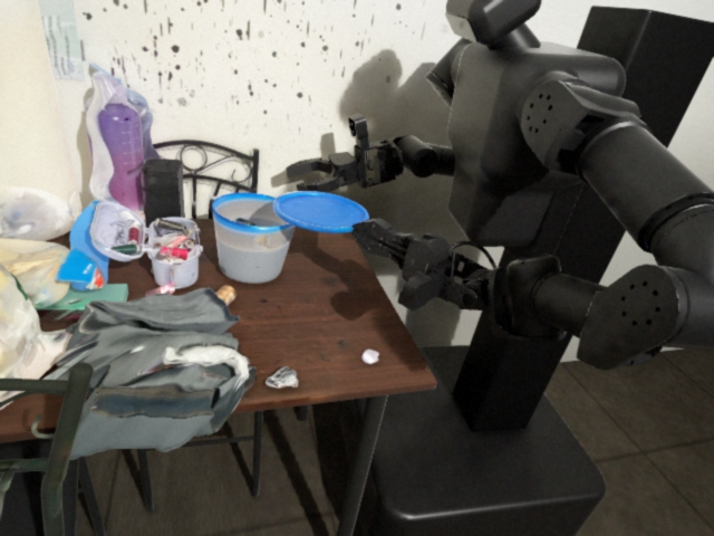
Depth-wise, which is further back, pixel column 413, row 255 or the purple water bottle at pixel column 118, row 168?
the purple water bottle at pixel column 118, row 168
The purple water bottle at pixel column 118, row 168 and pixel column 109, row 394: distance?
59.0cm
Where along the depth axis is pixel column 250, row 160, counting from the camera?
116.1cm
Okay, the translucent tub at pixel column 231, row 238 versus pixel column 488, row 294: which one's closer to the camera?
pixel column 488, row 294
Distance of pixel column 474, row 414 from the lens?
121.1cm
Can you tell how far pixel column 108, row 313 is from the camera?
66.1cm
Camera-to-pixel column 125, row 400 range?
57.5cm
Compute the depth of pixel column 109, row 394 in camera coordinates.
56.9cm
